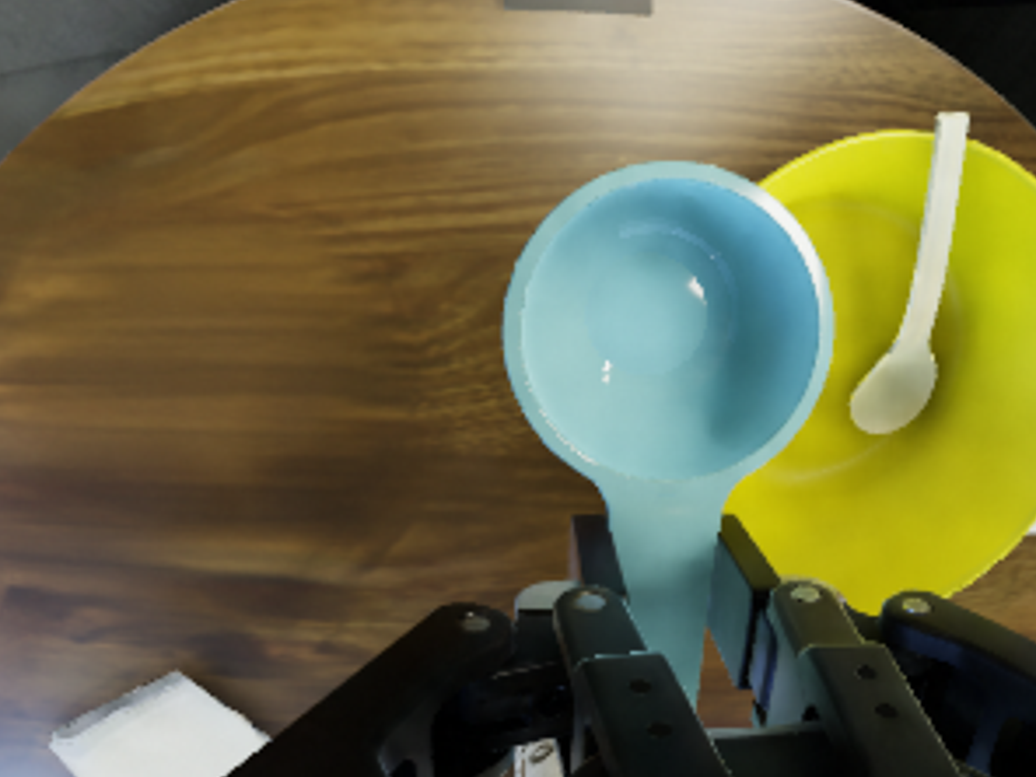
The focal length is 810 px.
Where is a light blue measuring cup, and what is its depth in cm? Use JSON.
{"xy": [659, 414], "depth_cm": 17.7}
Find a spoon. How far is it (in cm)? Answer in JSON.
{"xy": [904, 383], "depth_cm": 29.7}
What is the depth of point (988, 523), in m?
0.277
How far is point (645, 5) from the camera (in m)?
0.233
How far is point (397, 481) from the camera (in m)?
0.308
